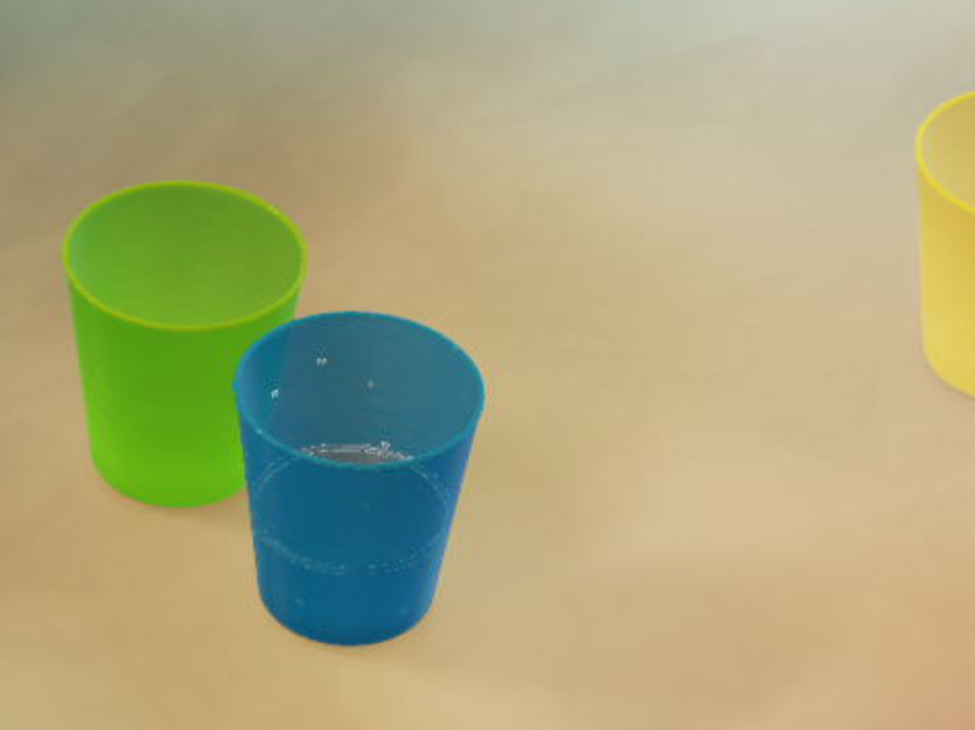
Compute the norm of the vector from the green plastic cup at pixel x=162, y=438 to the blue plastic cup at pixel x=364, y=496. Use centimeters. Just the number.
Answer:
10
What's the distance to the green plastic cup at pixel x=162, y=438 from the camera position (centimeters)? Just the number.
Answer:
196
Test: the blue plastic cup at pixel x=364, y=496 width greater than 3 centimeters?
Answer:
yes
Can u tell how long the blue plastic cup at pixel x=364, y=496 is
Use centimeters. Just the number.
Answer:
10
